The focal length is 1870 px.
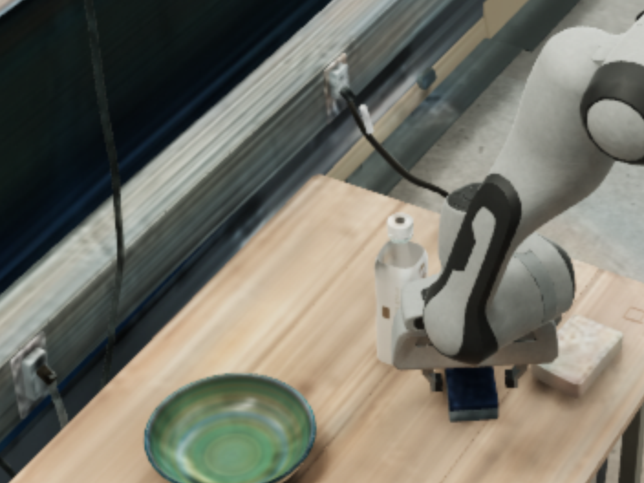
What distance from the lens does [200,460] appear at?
2231mm

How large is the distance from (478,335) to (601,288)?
506mm

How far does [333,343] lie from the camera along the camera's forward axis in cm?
239.6

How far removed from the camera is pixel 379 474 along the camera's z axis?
2.21m

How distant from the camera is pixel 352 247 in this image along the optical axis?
254.6cm

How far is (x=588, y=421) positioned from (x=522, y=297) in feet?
1.01

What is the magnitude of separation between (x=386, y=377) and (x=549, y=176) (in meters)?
0.55

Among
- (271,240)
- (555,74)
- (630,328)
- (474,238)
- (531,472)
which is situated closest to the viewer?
(555,74)

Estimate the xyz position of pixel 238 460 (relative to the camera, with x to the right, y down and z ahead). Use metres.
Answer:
(-0.099, 0.261, 2.229)

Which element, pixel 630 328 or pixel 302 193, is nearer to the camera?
pixel 630 328

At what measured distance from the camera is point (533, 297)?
202.8cm

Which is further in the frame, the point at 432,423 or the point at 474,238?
the point at 432,423

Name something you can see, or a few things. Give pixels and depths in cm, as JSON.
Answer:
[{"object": "green bowl", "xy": [227, 436], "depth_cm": 226.1}, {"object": "off-white sponge", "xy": [586, 363], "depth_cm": 230.7}]

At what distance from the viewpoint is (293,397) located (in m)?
2.26

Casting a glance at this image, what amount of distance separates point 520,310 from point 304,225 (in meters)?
0.62

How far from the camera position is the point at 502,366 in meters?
2.35

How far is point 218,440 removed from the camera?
2.26m

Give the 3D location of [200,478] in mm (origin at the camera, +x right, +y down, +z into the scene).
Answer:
(-143, 279, 2205)
